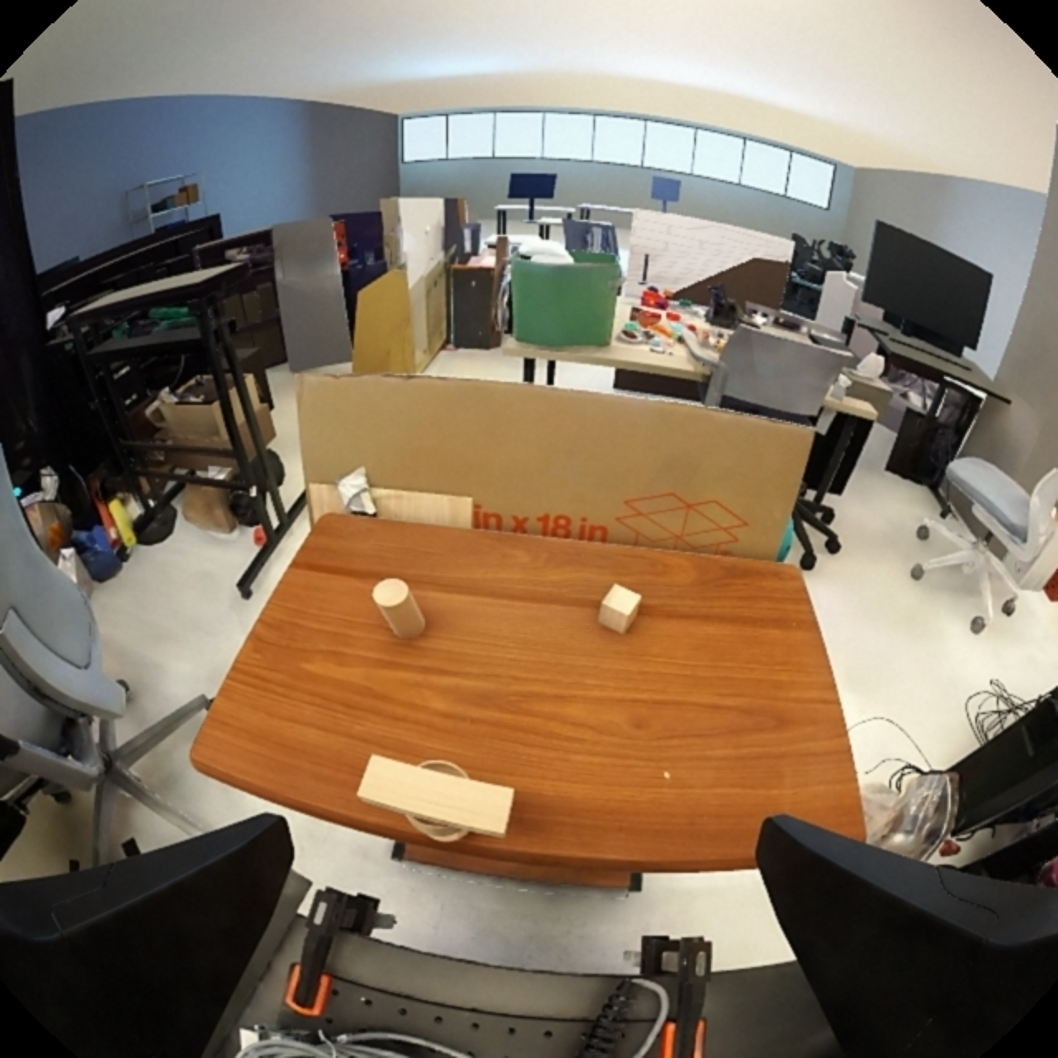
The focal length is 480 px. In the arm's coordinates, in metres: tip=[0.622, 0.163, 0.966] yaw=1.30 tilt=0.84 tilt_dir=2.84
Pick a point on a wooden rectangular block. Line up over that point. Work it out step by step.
Wooden rectangular block: at (409, 797)
Going straight down, the gripper lands at: (511, 926)
Error right in the image ≈ -0.062 m
Error up in the image ≈ 0.064 m
Image right, in the arm's axes = (cos(yaw), sin(yaw)) = (cos(1.30), sin(1.30)) = (0.267, 0.964)
Image up, in the arm's axes = (-sin(yaw), cos(yaw)) = (-0.964, 0.267)
Move = error right × image right + error up × image up = -0.062 × (0.267, 0.964) + 0.064 × (-0.964, 0.267) = (-0.078, -0.043) m
New position = tip + move = (0.622, 0.163) + (-0.078, -0.043) = (0.544, 0.120) m
Length of the move = √((-0.078)² + (-0.043)²) = 0.089 m
Already lined up (within 0.02 m)? 0.089 ≥ 0.02, so no
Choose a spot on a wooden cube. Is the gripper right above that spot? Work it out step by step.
Wooden cube: at (617, 605)
Going straight down, the gripper lands at: (511, 926)
Error right in the image ≈ 0.091 m
Error up in the image ≈ 0.263 m
Image right, in the arm's axes = (cos(yaw), sin(yaw)) = (cos(1.30), sin(1.30)) = (0.267, 0.964)
Image up, in the arm's axes = (-sin(yaw), cos(yaw)) = (-0.964, 0.267)
Move = error right × image right + error up × image up = 0.091 × (0.267, 0.964) + 0.263 × (-0.964, 0.267) = (-0.229, 0.158) m
New position = tip + move = (0.622, 0.163) + (-0.229, 0.158) = (0.393, 0.321) m
Length of the move = √((-0.229)² + 0.158²) = 0.278 m
Lined up (within 0.02 m)? 0.278 ≥ 0.02, so no
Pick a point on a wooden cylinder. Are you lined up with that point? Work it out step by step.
Wooden cylinder: at (386, 590)
Going straight down, the gripper lands at: (511, 926)
Error right in the image ≈ -0.114 m
Error up in the image ≈ 0.247 m
Image right, in the arm's axes = (cos(yaw), sin(yaw)) = (cos(1.30), sin(1.30)) = (0.267, 0.964)
Image up, in the arm's axes = (-sin(yaw), cos(yaw)) = (-0.964, 0.267)
Move = error right × image right + error up × image up = -0.114 × (0.267, 0.964) + 0.247 × (-0.964, 0.267) = (-0.269, -0.044) m
New position = tip + move = (0.622, 0.163) + (-0.269, -0.044) = (0.353, 0.119) m
Length of the move = √((-0.269)² + (-0.044)²) = 0.273 m
Lined up (within 0.02 m)? 0.273 ≥ 0.02, so no
